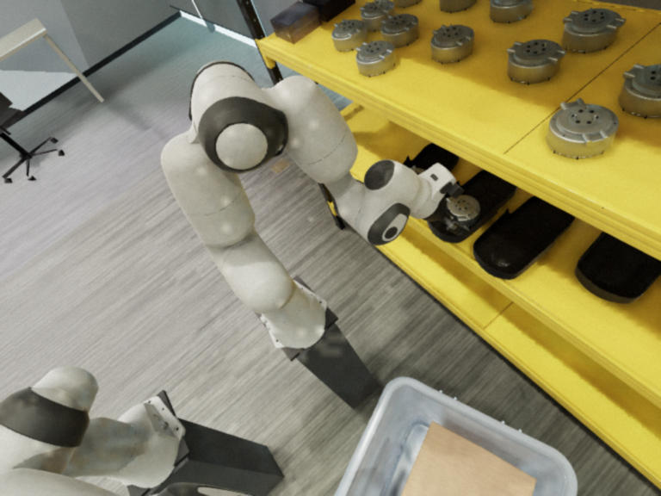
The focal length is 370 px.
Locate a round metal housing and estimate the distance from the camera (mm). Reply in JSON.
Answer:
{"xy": [592, 121], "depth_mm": 575}

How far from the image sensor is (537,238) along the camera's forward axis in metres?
0.976

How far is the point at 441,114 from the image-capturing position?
2.476 feet

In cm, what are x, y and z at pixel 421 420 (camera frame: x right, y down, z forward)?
(29.2, 55.4, 118.5)

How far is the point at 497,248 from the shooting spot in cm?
99.3

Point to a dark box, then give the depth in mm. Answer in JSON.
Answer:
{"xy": [296, 25], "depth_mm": 1094}

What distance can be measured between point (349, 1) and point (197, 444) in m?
1.382

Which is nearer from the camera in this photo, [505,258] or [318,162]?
[318,162]

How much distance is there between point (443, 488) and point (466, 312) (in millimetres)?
606

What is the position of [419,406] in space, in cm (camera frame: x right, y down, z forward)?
(25.9, 46.1, 107.2)

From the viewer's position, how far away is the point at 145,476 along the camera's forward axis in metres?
0.870

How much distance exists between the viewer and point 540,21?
2.731 feet

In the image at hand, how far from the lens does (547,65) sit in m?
0.693

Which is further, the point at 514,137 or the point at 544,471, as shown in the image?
the point at 544,471

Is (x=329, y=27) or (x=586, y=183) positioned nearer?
(x=586, y=183)

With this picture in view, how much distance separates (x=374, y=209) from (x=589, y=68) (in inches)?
19.17

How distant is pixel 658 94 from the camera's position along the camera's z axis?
1.893 ft

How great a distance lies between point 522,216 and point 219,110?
2.887ft

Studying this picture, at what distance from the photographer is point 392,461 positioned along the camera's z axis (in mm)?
1124
